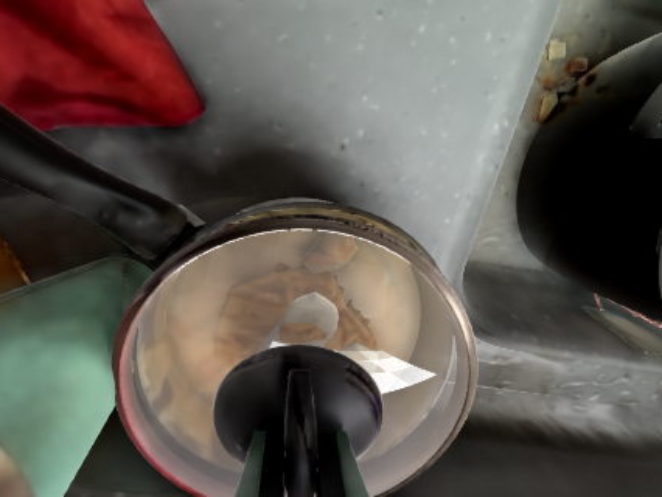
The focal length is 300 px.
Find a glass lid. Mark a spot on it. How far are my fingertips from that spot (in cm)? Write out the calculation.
Where the fingertips would meet: pixel (300, 461), depth ≈ 11.5 cm
Glass lid: pixel (365, 309), depth ≈ 12.0 cm
Ahead = object depth - fingertip depth = 12.0 - 11.5 = 0.5 cm
Right of the fingertips ≈ 2.7 cm
Down from the fingertips ≈ -5.8 cm
Straight-line distance = sqrt(ahead^2 + right^2 + down^2) = sqrt(0.5^2 + 2.7^2 + (-5.8)^2) = 6.4 cm
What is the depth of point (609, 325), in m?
0.278
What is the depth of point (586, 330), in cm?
27.1
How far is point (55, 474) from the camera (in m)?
0.096
